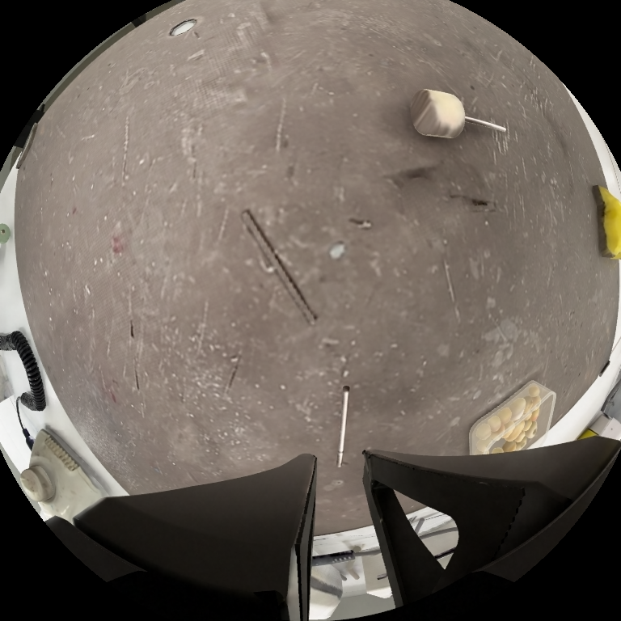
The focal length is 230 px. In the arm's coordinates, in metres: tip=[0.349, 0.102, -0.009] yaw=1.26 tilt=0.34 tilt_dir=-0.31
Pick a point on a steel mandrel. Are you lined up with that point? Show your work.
Steel mandrel: at (344, 406)
Where the gripper would land: (334, 430)
Error right in the picture ~ 0.002 m
Error up in the picture ~ 0.015 m
Picture right, in the arm's axes = (cos(yaw), sin(yaw)) = (cos(1.26), sin(1.26)) = (0.306, 0.952)
Picture up, in the arm's axes = (-sin(yaw), cos(yaw)) = (-0.952, 0.306)
Move = error right * picture right + error up * picture up = 0.002 * (0.306, 0.952) + 0.015 * (-0.952, 0.306) = (-0.014, 0.006) m
Target = tip + move = (0.349, 0.102) + (-0.014, 0.006) = (0.335, 0.108) m
Distance to move = sqrt((-0.014)**2 + 0.006**2) = 0.015 m
Lined up (within 0.02 m)? 0.015 < 0.02, so yes
